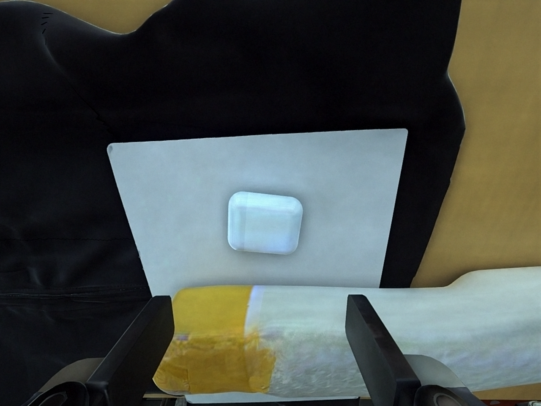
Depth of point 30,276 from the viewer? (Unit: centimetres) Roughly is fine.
Seen from the camera, point 30,276 lies at a depth of 20 cm.
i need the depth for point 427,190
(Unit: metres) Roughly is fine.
The camera sees point 427,190 at a depth of 0.18 m.
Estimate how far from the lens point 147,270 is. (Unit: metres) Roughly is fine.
Seen from the camera, point 147,270 lies at a depth of 0.19 m.
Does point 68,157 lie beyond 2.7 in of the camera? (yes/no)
yes
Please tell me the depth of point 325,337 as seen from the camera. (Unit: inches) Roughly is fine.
The camera is separated from point 325,337 by 6 in.
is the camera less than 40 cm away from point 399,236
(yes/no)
yes
